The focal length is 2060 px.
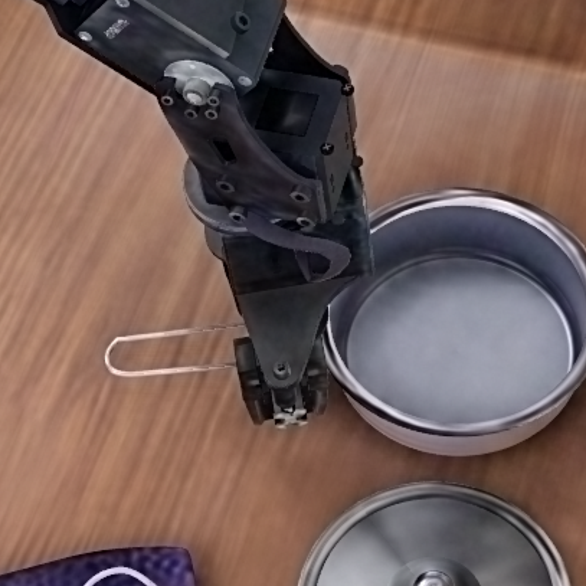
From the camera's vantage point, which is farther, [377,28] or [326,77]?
[377,28]

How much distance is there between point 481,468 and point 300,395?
0.088 m

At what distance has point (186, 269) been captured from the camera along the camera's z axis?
29.95 inches

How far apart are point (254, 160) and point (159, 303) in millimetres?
179

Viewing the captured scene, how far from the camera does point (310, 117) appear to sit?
0.593 meters

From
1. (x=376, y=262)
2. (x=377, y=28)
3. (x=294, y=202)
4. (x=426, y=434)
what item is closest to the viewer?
(x=294, y=202)

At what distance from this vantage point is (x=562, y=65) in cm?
80.2

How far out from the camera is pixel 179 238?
0.769 m

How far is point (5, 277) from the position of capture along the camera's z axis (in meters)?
0.764

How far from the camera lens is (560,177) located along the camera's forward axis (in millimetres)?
773

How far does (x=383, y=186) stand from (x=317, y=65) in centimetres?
17.5

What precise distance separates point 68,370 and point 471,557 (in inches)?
6.36

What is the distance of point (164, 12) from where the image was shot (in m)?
0.546

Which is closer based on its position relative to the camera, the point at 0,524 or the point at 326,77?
the point at 326,77

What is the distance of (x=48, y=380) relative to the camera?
738mm

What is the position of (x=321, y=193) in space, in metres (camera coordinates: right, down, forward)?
(0.008, -0.029, 0.594)

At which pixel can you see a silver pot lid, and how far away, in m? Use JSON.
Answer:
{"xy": [413, 566], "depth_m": 0.685}

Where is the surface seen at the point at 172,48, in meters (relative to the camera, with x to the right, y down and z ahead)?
(-0.033, -0.066, 0.558)
